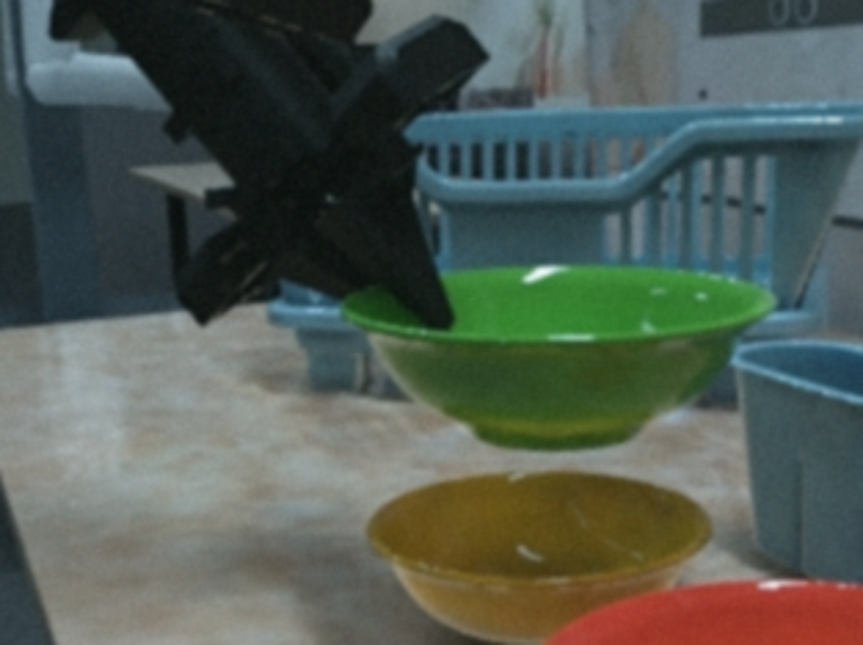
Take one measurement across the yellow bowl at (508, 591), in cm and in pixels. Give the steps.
Real size ≈ 11.7 cm
Edge pixels: (388, 560), (685, 560)
Apparent size = 685 − 388 = 297 px
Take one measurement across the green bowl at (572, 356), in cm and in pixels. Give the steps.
Real size ≈ 13.1 cm
Edge pixels: (381, 359), (729, 359)
Apparent size = 729 − 381 = 348 px
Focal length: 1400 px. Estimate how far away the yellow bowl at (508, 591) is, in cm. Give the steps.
Distance from the camera = focal length × real size ÷ apparent size = 1400 × 11.7 ÷ 297 = 55.2 cm
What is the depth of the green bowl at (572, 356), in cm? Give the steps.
Distance from the camera = focal length × real size ÷ apparent size = 1400 × 13.1 ÷ 348 = 52.7 cm
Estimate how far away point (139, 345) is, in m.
1.262
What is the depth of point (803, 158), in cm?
89.2
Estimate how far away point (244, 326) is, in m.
1.333
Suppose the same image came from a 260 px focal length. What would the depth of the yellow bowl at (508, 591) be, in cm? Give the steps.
Distance from the camera = focal length × real size ÷ apparent size = 260 × 11.7 ÷ 297 = 10.2 cm
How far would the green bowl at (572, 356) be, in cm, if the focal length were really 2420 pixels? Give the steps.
Distance from the camera = focal length × real size ÷ apparent size = 2420 × 13.1 ÷ 348 = 91.1 cm
